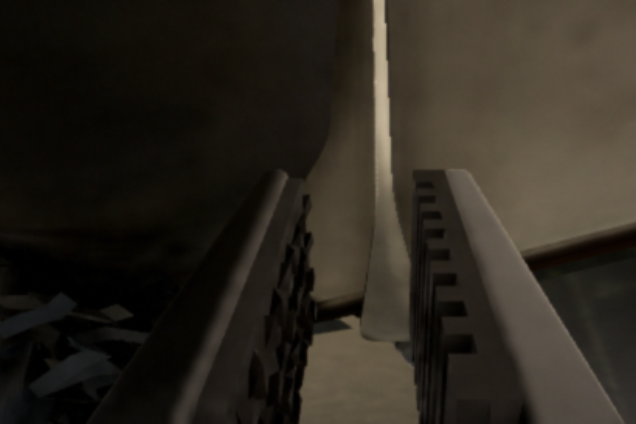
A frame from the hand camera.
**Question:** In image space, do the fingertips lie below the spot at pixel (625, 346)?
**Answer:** No.

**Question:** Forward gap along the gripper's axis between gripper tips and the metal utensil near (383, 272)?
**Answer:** Something like 46 mm.

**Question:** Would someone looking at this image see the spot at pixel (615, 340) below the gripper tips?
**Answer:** Yes.

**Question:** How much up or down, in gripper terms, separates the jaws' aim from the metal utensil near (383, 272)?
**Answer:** Around 33 mm down, I think.

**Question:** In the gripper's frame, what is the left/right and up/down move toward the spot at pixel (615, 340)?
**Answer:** To center the spot at pixel (615, 340) on the tool axis, the gripper moves 142 mm to the right and 170 mm down.

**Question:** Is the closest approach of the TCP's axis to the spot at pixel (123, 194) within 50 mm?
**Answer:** yes

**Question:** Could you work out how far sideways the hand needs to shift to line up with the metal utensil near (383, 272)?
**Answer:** Just about 3 mm to the right.

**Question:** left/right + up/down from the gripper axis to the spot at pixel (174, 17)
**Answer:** Move 24 mm to the left and 30 mm up to align with the spot at pixel (174, 17).

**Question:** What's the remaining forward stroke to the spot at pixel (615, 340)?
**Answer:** About 184 mm.

